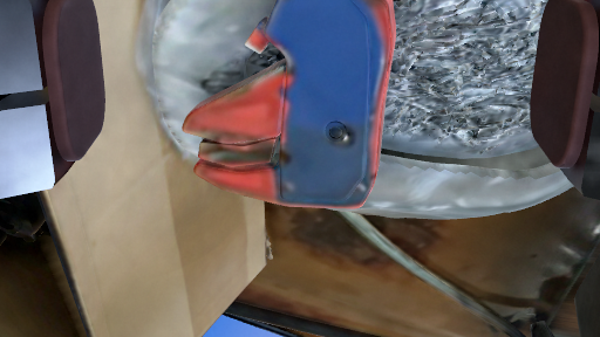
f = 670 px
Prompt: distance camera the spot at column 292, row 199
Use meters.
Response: 0.257m.

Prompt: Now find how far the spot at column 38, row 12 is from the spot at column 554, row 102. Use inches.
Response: 3.6in.

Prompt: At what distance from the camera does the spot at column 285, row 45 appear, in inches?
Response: 9.1in.

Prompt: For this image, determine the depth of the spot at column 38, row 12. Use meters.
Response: 0.109m.

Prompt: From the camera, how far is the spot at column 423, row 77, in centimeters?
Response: 27.8cm.

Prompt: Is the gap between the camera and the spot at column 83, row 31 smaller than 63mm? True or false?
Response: False.

